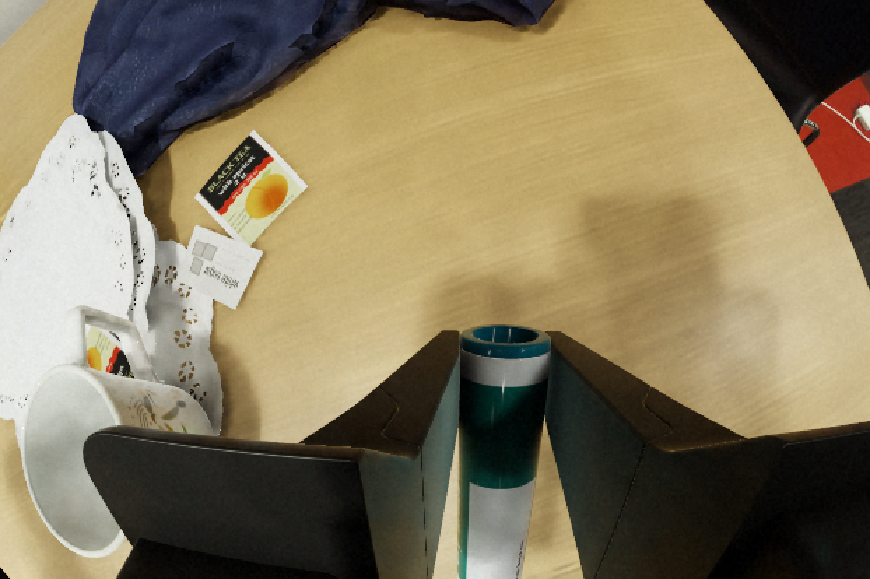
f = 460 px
(1) What vertical correction in the tool frame aligns the tool tip with the tea packet seen at <246, 209>? [cm]
Solution: 0.2 centimetres up.
(2) Which way should I jog the tool to line it up with the navy cloth seen at <241, 0>, left or right?
1) left
2) right
Solution: 1
(3) In this image, is the doily seen at <67, 266> less than 47 centimetres from the tips of the fingers?
1) Yes
2) No
Solution: 1
(4) How far the fingers are from the white sugar packet seen at <217, 259>?
1) 21.5 centimetres
2) 10.1 centimetres
3) 4.8 centimetres
Solution: 1
(5) Estimate how far the tea packet seen at <246, 209> sits to the left or right of the gripper tips.
1) 13.8 centimetres to the left
2) 13.8 centimetres to the right
Solution: 1
(6) Tell me how much farther the gripper must advance to line up with the navy cloth seen at <241, 0>.
1) 21.9 centimetres
2) 40.5 centimetres
Solution: 1
(7) How far must I push the gripper forward so the fingertips line up with the tea packet seen at <246, 209>?
1) 16.7 centimetres
2) 10.1 centimetres
3) 6.1 centimetres
4) 3.6 centimetres
Solution: 1
